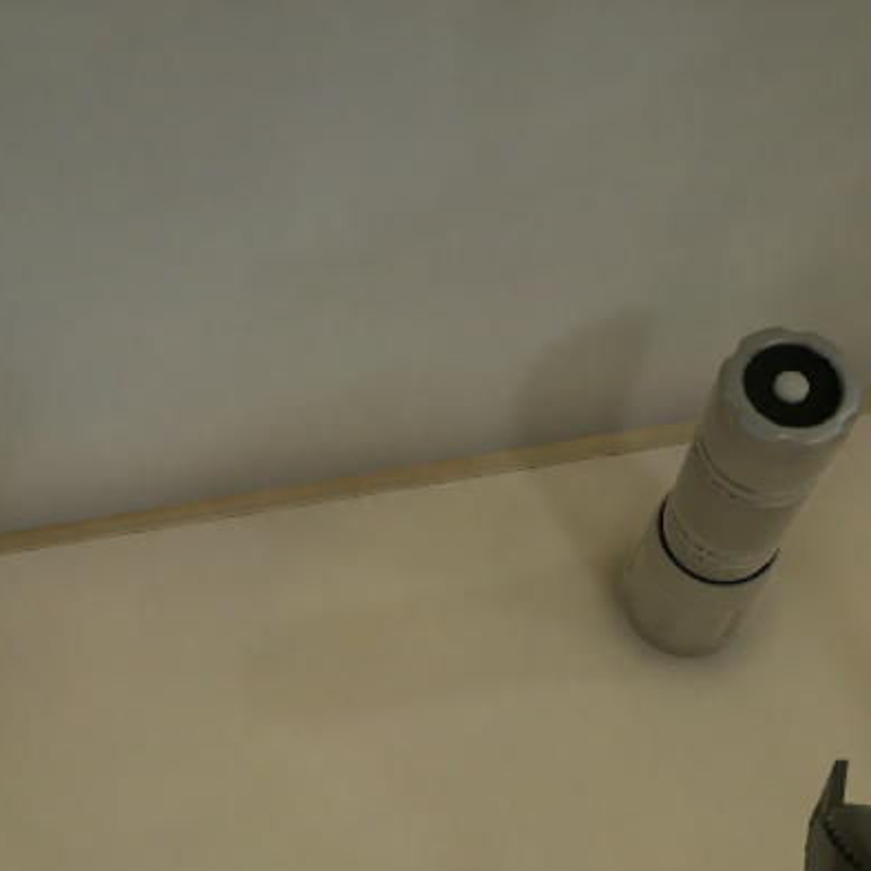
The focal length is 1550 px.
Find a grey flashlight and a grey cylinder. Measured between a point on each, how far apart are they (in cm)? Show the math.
Grey flashlight: at (688, 551), depth ≈ 33.2 cm
Grey cylinder: at (757, 387), depth ≈ 28.6 cm
Offset in the image plane ≈ 3.3 cm
Depth offset = 33.2 − 28.6 = 4.6 cm
Total distance = √(offset in the image plane² + depth offset²) = √(3.3² + 4.6²) = 5.7 cm
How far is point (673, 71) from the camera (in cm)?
27.3
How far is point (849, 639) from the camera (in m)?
0.376
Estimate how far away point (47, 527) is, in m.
0.387
